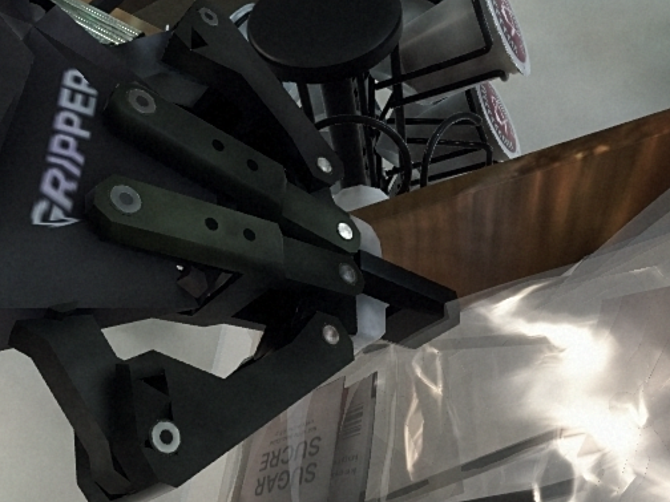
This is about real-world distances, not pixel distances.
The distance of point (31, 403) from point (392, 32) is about 47 cm.
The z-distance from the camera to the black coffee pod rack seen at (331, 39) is 28 cm.
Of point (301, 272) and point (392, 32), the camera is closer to point (301, 272).
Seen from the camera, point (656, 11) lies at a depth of 76 cm.
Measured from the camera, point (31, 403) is 59 cm away.
